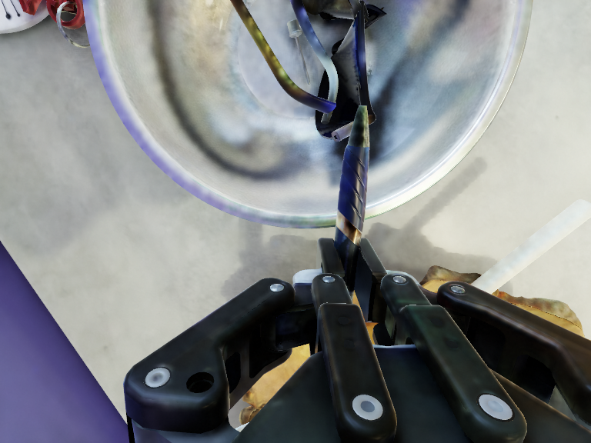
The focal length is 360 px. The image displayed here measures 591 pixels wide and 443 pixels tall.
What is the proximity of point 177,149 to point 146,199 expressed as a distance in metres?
0.083

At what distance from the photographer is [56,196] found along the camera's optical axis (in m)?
0.252

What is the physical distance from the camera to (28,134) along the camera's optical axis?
24.2cm

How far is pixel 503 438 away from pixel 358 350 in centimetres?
3.1

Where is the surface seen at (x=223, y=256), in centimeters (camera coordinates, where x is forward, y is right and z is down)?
(26.4, -5.3, 2.6)

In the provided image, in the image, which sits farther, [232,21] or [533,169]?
[533,169]

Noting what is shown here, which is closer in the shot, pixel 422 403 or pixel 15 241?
pixel 422 403

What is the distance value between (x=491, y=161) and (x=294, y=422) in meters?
0.240

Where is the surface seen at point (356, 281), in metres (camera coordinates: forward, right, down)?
(0.158, 0.027, 0.027)

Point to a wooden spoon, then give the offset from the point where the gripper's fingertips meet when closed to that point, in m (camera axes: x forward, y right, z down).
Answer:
(544, 238), offset (0.024, 0.114, -0.009)

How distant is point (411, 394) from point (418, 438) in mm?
11

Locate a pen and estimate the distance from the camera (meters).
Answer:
(348,199), 0.143 meters

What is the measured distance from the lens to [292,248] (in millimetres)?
264

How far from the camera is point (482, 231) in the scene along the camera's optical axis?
0.863ft

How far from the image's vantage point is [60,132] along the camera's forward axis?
0.795 feet

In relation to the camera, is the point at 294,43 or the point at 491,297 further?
the point at 294,43

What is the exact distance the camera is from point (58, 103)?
0.781 feet

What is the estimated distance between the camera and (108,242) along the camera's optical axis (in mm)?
260

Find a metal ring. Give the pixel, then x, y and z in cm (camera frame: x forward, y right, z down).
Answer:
(61, 8), at (20.6, -13.4, -12.2)

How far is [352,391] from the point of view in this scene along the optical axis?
7.2 cm
